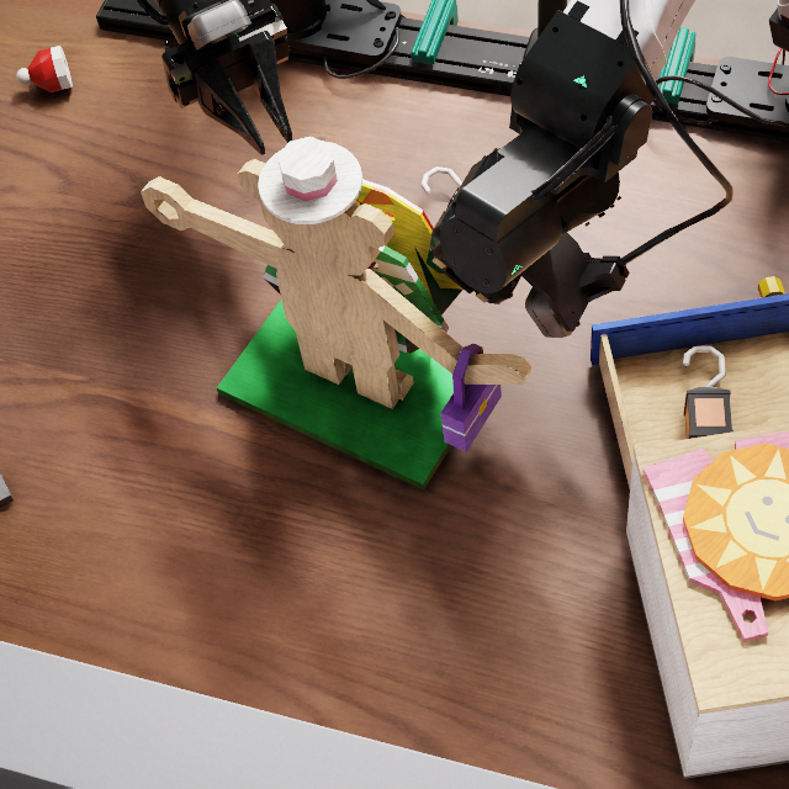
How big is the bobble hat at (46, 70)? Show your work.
Physical size: about 5.3 cm
Edges: (16, 78), (67, 66)
Size in pixels = sqrt((67 - 16)^2 + (78 - 66)^2) = 52 px
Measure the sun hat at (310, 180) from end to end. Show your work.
Physical size: about 7.2 cm
Edges: (258, 180), (362, 180)
Size in pixels = 362 - 258 = 104 px
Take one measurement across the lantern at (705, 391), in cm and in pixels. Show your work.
Physical size: about 3.3 cm
Edges: (686, 393), (729, 390)
Size in pixels = sqrt((729 - 686)^2 + (393 - 390)^2) = 43 px
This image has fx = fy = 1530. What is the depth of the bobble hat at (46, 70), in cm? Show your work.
Depth = focal length * physical size / size in pixels = 1530 * 5.3 / 52 = 155.9 cm
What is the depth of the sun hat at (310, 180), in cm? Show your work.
Depth = focal length * physical size / size in pixels = 1530 * 7.2 / 104 = 105.9 cm
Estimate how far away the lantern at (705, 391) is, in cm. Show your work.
Depth = focal length * physical size / size in pixels = 1530 * 3.3 / 43 = 117.4 cm
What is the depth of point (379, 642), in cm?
116.4
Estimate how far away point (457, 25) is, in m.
1.503
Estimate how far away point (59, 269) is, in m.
1.384
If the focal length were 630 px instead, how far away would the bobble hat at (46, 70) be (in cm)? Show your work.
Depth = focal length * physical size / size in pixels = 630 * 5.3 / 52 = 64.2 cm
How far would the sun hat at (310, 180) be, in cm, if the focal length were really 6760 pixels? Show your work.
Depth = focal length * physical size / size in pixels = 6760 * 7.2 / 104 = 468.0 cm
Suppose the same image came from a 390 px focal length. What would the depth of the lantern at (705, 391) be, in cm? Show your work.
Depth = focal length * physical size / size in pixels = 390 * 3.3 / 43 = 29.9 cm
